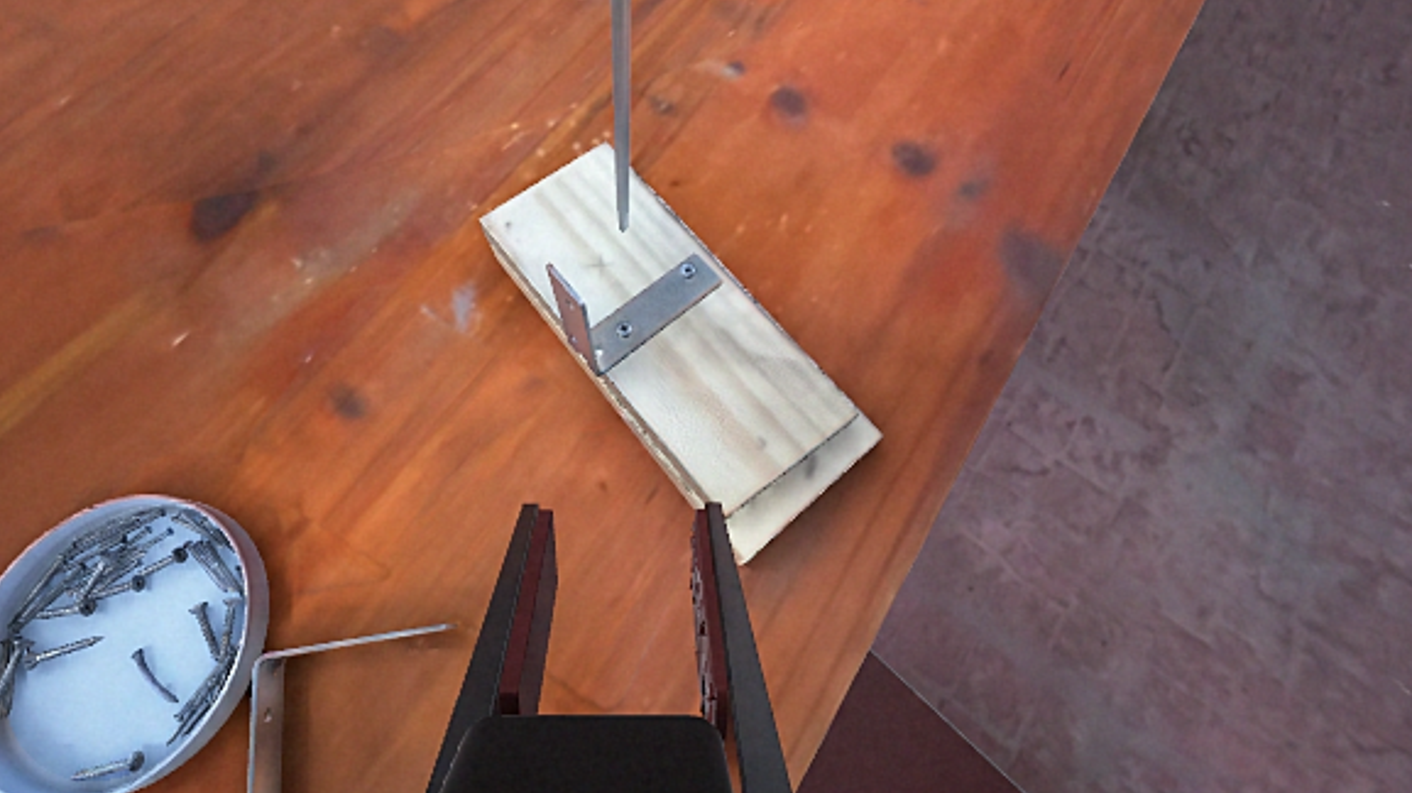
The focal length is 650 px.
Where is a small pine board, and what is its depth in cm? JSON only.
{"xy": [732, 417], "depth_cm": 23.4}
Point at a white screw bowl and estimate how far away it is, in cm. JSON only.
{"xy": [37, 740], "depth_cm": 21.9}
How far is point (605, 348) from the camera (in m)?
0.24
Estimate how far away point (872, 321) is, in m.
0.28
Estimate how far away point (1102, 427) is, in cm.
111.3
